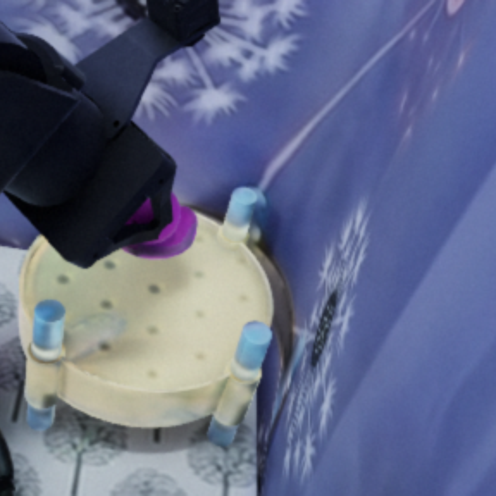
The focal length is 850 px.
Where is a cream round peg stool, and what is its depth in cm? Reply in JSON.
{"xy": [161, 316], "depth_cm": 51.5}
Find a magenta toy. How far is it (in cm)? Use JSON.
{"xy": [183, 226], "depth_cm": 49.5}
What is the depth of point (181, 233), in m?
0.49
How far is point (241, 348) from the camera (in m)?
0.47
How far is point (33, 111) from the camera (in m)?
0.32
